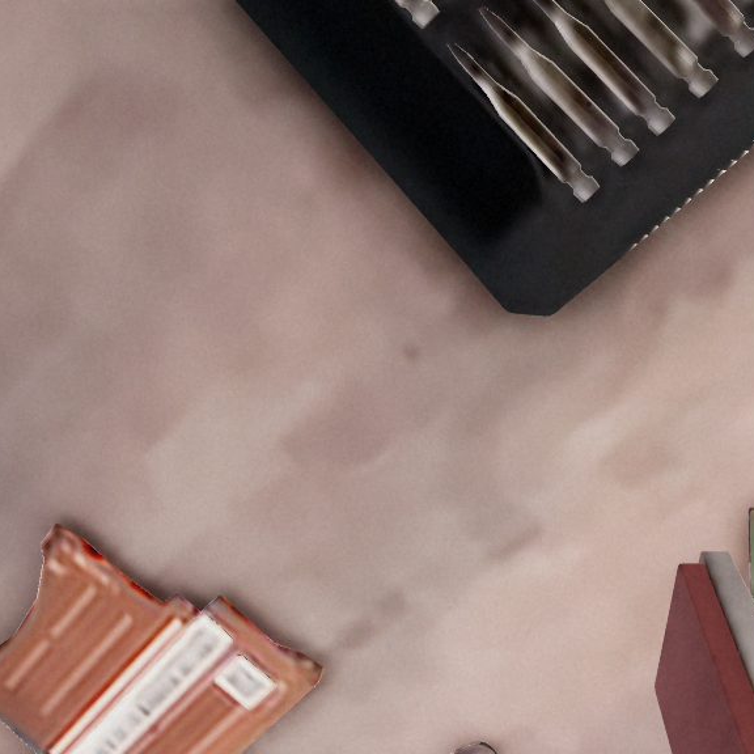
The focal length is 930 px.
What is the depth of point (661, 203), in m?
0.14
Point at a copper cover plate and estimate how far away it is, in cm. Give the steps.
Location: (227, 689)
Edges: (19, 626), (262, 733)
Apparent size = sqrt((262 - 19)^2 + (733 - 626)^2) = 266 px
Physical size: about 6.0 cm
Depth = focal length * physical size / apparent size = 930 * 6.0 / 266 = 21.0 cm
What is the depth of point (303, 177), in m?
0.16
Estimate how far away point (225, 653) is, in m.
0.20
